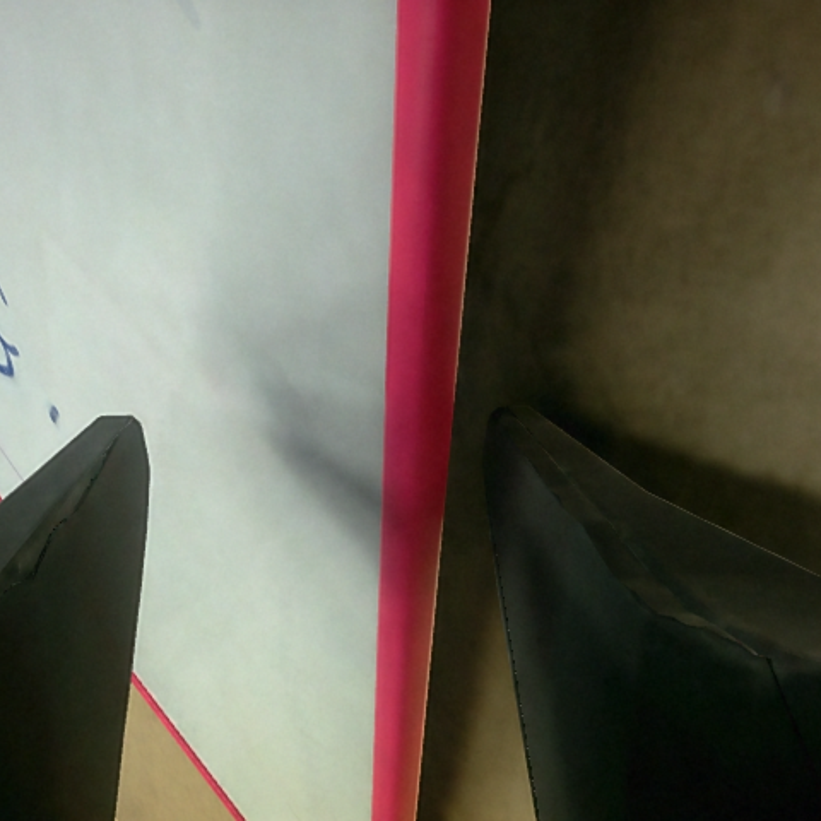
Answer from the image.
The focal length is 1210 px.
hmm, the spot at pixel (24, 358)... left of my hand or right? left
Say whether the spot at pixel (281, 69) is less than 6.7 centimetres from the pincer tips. yep
